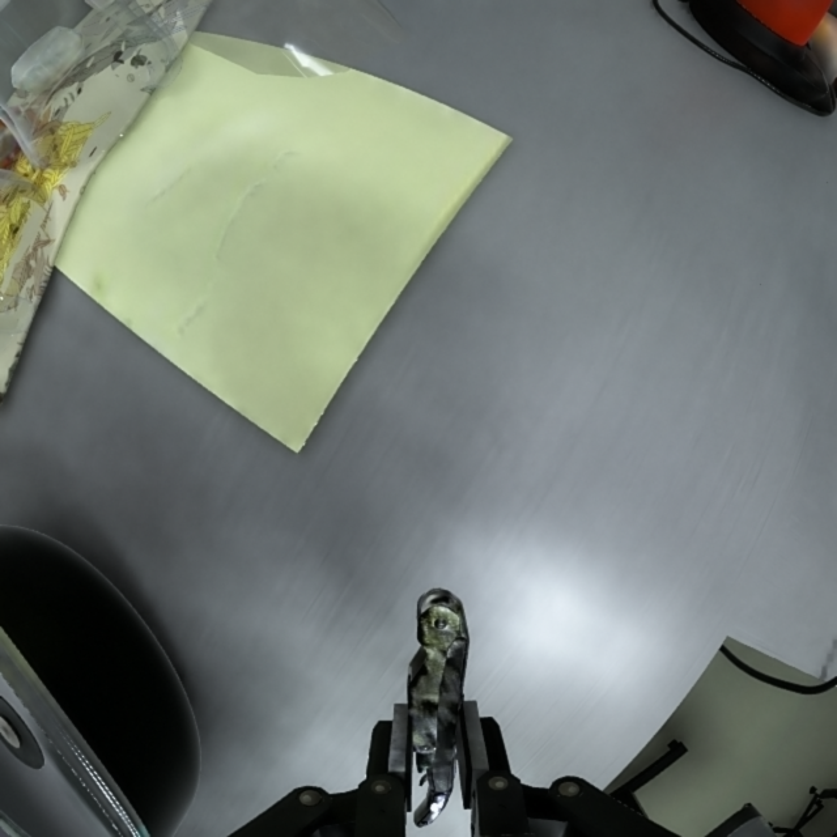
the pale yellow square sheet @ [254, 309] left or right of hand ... left
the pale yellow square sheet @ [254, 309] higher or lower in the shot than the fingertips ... higher
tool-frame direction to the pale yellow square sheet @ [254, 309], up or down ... up
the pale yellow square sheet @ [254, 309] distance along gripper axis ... 8 cm
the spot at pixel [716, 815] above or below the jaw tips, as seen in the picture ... below
